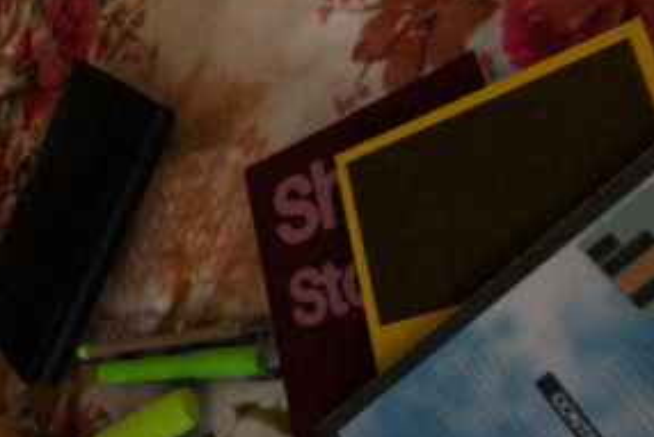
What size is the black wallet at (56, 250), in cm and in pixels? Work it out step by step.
True size ≈ 18.8 cm
Endpoints: (9, 362), (128, 84)
Size in the image = √((128 − 9)² + (362 − 84)²) = 302 px
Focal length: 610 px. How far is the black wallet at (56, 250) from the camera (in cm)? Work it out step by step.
Depth = focal length × true size ÷ size in the image = 610 × 18.8 ÷ 302 = 38.0 cm
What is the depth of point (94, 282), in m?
0.37
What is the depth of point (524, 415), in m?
0.19
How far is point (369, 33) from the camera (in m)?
0.30
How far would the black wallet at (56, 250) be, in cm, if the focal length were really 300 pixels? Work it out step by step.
Depth = focal length × true size ÷ size in the image = 300 × 18.8 ÷ 302 = 18.7 cm
